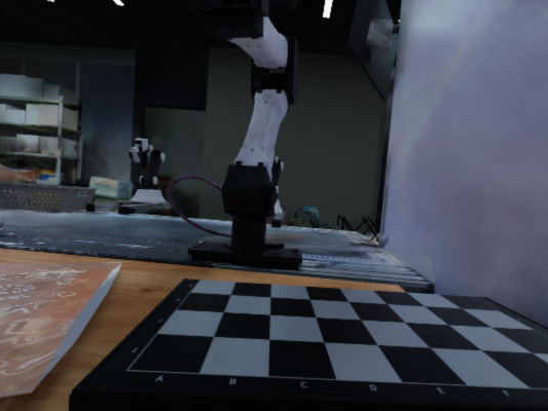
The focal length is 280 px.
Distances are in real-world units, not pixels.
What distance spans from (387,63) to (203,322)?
3.266 ft

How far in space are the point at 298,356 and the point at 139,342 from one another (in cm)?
9.4

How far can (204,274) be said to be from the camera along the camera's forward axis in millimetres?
421

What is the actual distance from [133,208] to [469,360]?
3.724 ft

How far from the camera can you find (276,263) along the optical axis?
479 mm

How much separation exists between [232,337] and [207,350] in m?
0.02

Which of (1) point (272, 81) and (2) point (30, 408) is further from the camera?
(1) point (272, 81)

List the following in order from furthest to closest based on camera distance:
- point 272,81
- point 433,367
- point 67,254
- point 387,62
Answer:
point 387,62 → point 272,81 → point 67,254 → point 433,367

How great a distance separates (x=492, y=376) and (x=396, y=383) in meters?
0.06

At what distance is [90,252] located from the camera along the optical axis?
19.53 inches

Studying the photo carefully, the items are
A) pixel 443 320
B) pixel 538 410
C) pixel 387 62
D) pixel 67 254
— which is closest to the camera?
pixel 538 410

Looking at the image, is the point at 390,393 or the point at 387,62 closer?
the point at 390,393

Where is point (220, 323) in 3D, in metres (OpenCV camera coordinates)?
(-0.037, 0.082, 0.197)

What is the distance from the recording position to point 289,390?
5.27 inches

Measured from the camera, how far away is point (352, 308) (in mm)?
235

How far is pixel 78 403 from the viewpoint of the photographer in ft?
0.41

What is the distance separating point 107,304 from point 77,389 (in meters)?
0.20

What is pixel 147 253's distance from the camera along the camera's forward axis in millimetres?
514

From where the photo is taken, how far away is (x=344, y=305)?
0.24m

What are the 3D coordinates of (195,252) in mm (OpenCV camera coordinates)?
(-132, 80, 486)

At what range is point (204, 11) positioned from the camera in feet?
1.15

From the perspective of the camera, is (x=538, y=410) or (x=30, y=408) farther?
(x=30, y=408)

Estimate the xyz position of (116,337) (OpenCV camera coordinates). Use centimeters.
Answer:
(-13.2, 11.1, 24.2)
